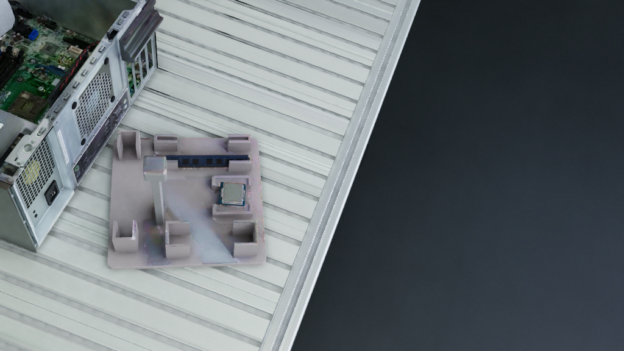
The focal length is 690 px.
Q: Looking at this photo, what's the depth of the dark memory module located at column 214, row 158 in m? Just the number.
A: 1.022
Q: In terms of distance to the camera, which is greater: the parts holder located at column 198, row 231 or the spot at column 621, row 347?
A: spot at column 621, row 347
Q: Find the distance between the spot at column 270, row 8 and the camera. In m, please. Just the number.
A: 1.232
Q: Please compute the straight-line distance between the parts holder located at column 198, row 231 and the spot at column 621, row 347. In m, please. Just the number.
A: 1.388
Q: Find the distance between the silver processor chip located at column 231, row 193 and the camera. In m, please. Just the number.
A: 1.006
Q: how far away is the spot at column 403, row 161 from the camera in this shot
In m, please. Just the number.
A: 2.083
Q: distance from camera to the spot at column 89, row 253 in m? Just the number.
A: 0.951
